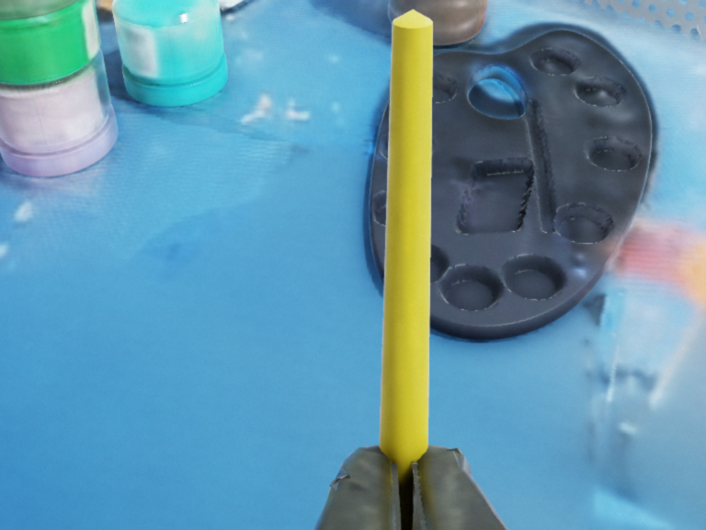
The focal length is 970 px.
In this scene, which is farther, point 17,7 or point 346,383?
point 17,7

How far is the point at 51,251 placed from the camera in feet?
1.53

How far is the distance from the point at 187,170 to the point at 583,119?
21.5 centimetres

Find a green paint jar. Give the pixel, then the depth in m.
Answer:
[19,52], 0.453 m

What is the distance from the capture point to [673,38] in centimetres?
60.6

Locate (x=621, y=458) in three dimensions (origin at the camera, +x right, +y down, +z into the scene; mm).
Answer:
(105, 75, 378)

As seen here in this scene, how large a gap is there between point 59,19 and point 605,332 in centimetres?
28.7

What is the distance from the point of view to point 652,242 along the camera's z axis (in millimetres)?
469

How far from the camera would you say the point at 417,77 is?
0.08 m

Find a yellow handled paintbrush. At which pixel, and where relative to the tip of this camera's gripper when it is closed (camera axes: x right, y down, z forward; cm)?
[413,132], offset (0.0, -3.5, -2.5)

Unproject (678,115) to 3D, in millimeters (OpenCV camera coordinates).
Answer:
(183, -84, 545)

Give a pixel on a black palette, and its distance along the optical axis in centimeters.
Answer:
(528,191), 48.5 centimeters

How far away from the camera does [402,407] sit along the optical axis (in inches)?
3.66

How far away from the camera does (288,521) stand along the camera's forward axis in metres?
0.36

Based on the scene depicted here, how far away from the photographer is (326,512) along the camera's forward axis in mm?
85

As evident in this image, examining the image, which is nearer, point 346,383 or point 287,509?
point 287,509

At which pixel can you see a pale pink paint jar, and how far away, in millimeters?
[57, 124], 487 millimeters

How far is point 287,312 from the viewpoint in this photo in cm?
43.7

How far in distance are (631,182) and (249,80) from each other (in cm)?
23.0

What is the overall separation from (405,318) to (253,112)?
47.6 cm

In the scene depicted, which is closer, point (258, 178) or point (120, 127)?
point (258, 178)
